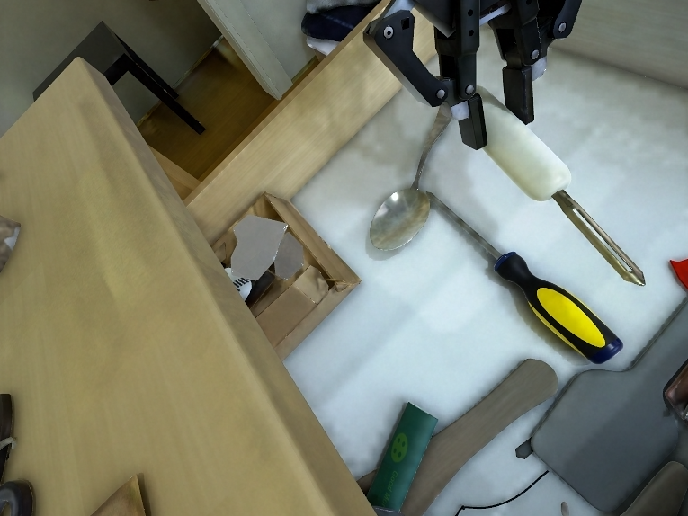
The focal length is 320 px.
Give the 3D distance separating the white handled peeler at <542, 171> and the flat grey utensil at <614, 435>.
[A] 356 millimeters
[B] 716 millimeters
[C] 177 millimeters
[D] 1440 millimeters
[C]
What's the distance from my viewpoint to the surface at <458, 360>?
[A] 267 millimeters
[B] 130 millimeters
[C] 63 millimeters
[A]
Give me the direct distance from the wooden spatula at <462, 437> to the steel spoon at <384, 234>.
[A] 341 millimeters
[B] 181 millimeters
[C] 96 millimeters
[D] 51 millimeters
[B]
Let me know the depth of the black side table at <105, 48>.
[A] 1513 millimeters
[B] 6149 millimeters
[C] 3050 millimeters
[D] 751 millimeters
[A]
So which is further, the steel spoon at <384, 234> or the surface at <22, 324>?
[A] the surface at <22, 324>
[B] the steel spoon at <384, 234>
[B]
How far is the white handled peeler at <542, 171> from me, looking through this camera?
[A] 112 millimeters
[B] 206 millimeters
[B]
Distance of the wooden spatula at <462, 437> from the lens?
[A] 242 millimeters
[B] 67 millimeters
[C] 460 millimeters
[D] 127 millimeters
[A]
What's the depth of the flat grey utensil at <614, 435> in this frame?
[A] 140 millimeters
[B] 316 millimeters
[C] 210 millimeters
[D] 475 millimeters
[C]
